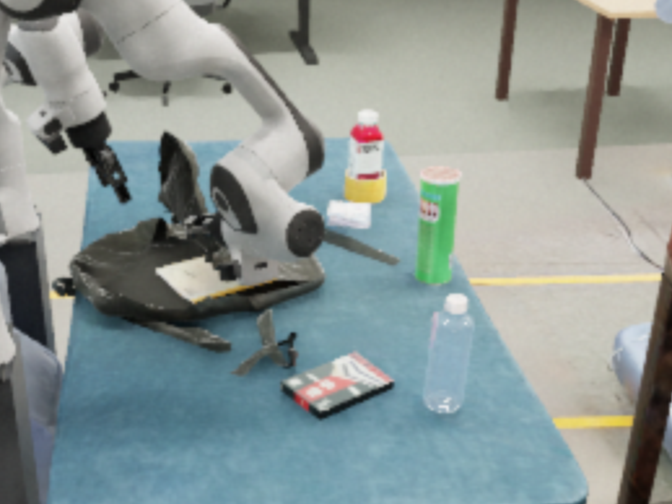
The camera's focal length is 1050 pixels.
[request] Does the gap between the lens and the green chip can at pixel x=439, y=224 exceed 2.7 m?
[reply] no
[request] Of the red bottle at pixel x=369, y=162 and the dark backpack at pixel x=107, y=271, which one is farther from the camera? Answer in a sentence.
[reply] When the dark backpack at pixel x=107, y=271 and the red bottle at pixel x=369, y=162 are compared by camera distance, the farther is the red bottle.
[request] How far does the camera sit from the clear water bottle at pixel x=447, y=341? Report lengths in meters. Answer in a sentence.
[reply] The camera sees the clear water bottle at pixel x=447, y=341 at a depth of 1.49 m.
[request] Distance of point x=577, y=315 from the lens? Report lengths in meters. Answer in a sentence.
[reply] In this image, the depth of point x=577, y=315 is roughly 3.43 m.
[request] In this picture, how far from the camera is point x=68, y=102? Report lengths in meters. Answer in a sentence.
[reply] The depth of point x=68, y=102 is 1.69 m.
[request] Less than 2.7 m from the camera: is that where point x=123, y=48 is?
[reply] yes
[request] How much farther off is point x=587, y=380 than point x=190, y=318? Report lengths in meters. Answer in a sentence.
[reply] Seen from the camera, point x=587, y=380 lies further off than point x=190, y=318 by about 1.34 m.
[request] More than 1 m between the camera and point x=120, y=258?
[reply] yes
